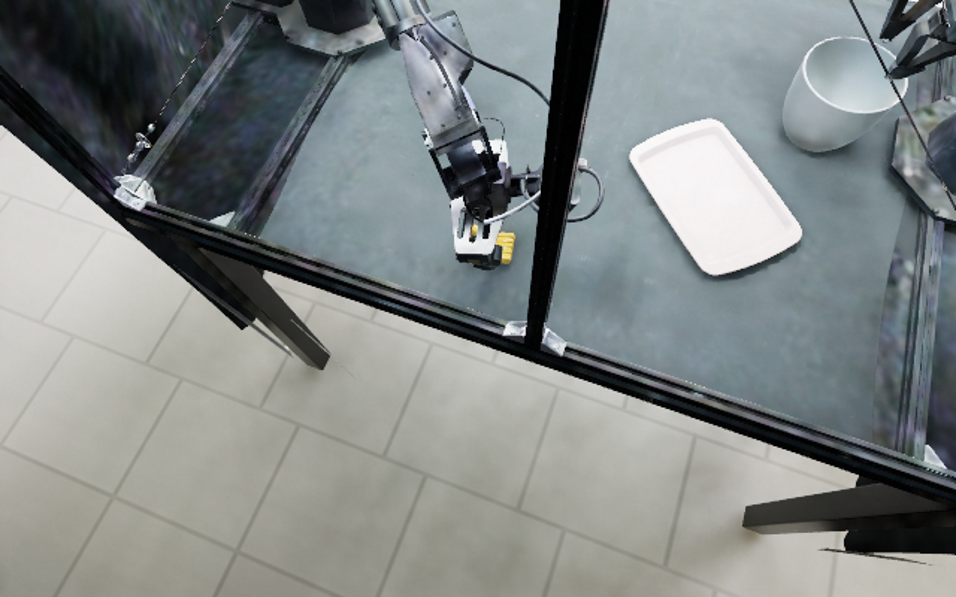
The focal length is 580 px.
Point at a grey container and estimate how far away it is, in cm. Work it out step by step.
Location: (826, 87)
Edges: (809, 50), (854, 140)
Size in pixels = √((854 − 809)² + (140 − 50)²) = 101 px
True size ≈ 12.9 cm
Distance from the camera = focal length × true size ÷ size in pixels = 580 × 12.9 ÷ 101 = 74.1 cm
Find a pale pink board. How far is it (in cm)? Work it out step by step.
Location: (704, 205)
Edges: (671, 130), (760, 262)
Size in pixels = √((760 − 671)² + (262 − 130)²) = 159 px
True size ≈ 22.5 cm
Distance from the camera = focal length × true size ÷ size in pixels = 580 × 22.5 ÷ 159 = 82.1 cm
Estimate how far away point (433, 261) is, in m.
0.77
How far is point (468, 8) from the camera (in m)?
0.95
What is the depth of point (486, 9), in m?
0.95
